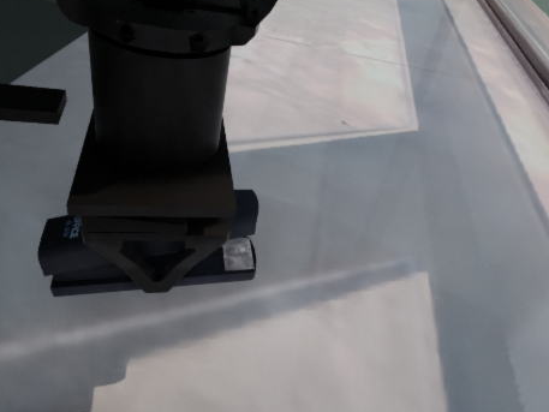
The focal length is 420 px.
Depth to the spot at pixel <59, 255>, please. 23.4 centimeters
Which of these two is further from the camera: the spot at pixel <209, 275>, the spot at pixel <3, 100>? the spot at pixel <209, 275>
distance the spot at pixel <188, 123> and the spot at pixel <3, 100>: 7.8 centimeters
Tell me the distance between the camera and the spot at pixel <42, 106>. 18.5 centimeters
